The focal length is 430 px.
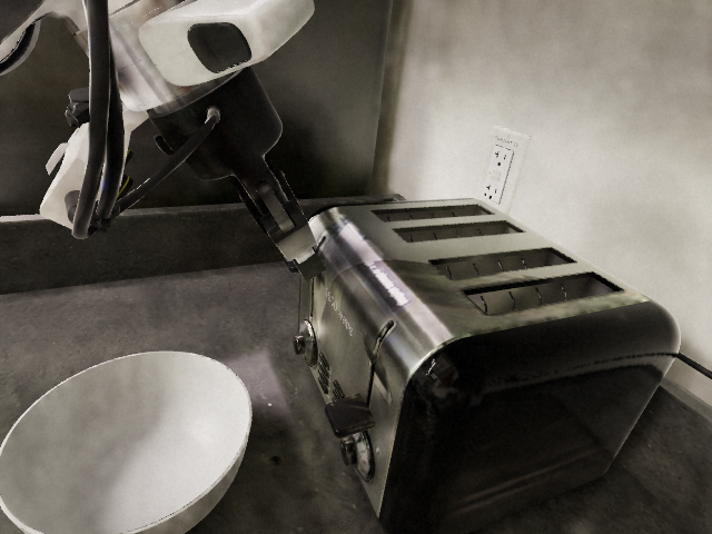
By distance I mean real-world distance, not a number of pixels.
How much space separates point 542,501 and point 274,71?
607mm

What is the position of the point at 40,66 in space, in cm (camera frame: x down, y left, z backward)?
(-23.4, 36.7, -49.8)

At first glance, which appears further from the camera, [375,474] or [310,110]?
[310,110]

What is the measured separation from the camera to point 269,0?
21.3 centimetres

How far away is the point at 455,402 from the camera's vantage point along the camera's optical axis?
0.25 m

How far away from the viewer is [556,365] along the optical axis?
274 mm

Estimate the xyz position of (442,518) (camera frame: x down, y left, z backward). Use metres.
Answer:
(0.181, -0.062, -0.307)

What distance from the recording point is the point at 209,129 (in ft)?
0.72

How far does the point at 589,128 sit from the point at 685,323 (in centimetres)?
20.6

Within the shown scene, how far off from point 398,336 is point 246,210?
16.87 inches

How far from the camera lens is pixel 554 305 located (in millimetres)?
310

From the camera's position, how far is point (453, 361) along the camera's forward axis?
0.836 feet

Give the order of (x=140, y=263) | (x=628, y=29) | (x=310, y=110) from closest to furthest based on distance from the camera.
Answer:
1. (x=628, y=29)
2. (x=140, y=263)
3. (x=310, y=110)

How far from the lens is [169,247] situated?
620 millimetres

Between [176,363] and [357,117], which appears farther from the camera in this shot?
[357,117]

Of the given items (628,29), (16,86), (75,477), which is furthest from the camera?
(16,86)

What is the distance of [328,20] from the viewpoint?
61.1cm

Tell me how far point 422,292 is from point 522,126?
1.026ft

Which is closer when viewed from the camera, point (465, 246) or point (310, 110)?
point (465, 246)

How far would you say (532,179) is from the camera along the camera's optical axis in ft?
1.66

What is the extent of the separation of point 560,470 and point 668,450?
115 mm

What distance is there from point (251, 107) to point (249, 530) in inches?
12.22

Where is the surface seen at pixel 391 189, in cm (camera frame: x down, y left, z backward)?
(-14.4, -6.5, -79.8)
